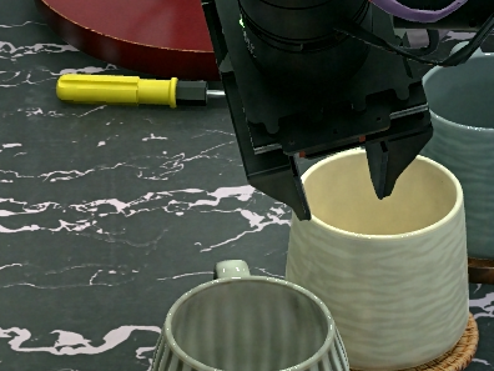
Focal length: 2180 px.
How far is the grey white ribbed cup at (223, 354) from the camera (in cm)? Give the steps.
True span ≈ 9.7 cm
Edges: (153, 354), (346, 354)
Span in the image = 346 − 153 = 193 px
Distance from the camera = focal length × true span ÷ span in the image = 2180 × 9.7 ÷ 193 = 109.6 cm
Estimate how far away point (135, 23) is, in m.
1.544
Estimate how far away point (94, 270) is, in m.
1.298
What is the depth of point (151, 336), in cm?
124.0
